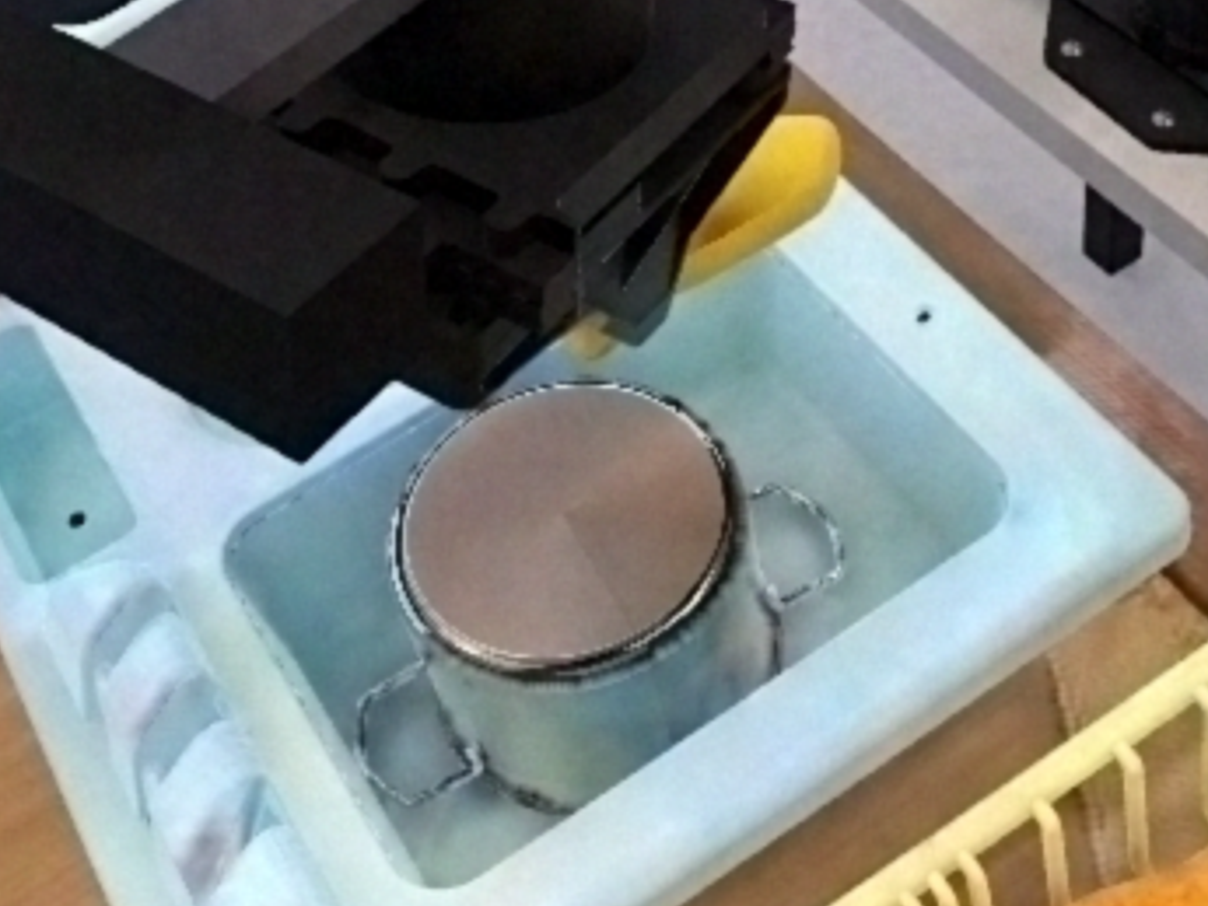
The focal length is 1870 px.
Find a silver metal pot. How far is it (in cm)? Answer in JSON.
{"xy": [505, 564], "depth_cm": 44.5}
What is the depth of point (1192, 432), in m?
0.565
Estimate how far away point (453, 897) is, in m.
0.405
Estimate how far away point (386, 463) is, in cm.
50.3
